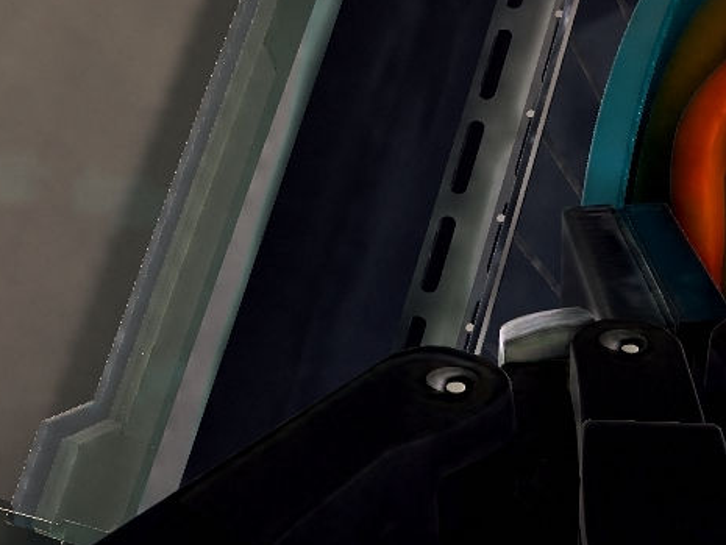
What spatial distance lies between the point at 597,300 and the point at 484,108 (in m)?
0.17

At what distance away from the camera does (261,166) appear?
24.0 cm

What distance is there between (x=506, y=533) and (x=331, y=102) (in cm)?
16.9

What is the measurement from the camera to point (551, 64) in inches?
8.79

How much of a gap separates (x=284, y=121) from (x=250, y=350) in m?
0.05

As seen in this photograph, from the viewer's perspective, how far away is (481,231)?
29.8cm

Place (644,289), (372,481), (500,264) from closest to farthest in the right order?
(372,481) → (644,289) → (500,264)

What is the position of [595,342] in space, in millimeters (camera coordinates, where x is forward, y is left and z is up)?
(126, -23, -7)

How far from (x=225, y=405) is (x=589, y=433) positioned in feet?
0.54

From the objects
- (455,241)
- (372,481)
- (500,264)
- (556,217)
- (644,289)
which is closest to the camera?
(372,481)

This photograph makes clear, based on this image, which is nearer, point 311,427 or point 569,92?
point 311,427

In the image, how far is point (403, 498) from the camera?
0.11 metres

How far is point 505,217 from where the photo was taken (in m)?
0.22

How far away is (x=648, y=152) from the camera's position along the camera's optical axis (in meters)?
0.18

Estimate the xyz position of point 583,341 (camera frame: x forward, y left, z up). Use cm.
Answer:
(12.6, -2.2, -0.7)

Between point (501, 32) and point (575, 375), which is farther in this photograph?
point (501, 32)

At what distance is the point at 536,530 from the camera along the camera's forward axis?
0.408 feet

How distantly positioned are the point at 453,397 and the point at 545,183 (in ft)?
0.90

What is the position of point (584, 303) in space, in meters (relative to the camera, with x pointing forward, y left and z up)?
(0.150, -0.026, -0.004)

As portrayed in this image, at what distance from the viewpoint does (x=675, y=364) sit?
12.1 centimetres

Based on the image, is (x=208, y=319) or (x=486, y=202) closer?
(x=208, y=319)

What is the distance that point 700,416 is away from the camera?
0.369 feet

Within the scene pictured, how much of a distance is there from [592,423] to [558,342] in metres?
0.03
